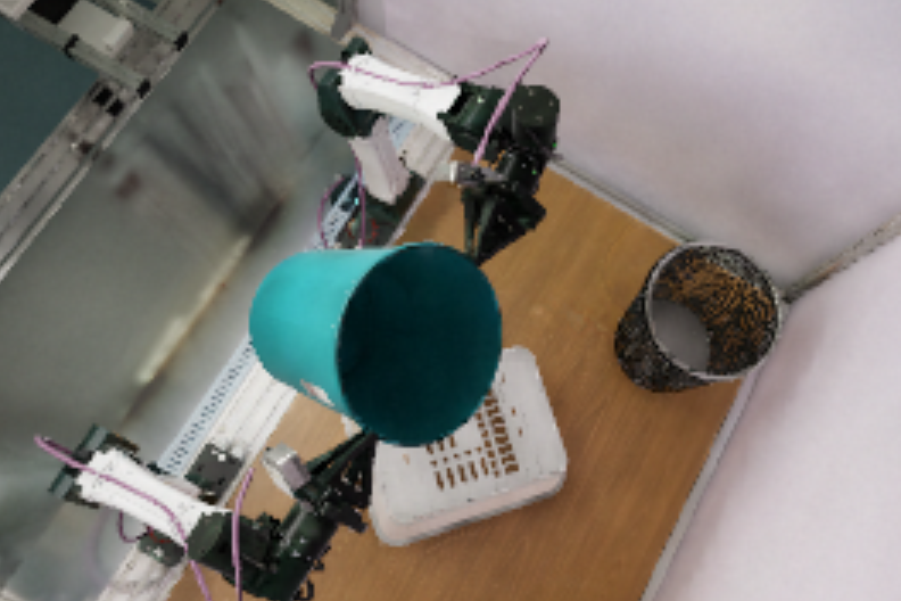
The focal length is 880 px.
In reality, the teal bucket at <387, 356> is 0.32 m wide.
From the viewpoint of this photo, the white plastic tub at <401, 486> is 1.40 m away.
The real-world distance between the teal bucket at <387, 356> and the white plastic tub at <401, 486> is approximately 0.24 m.
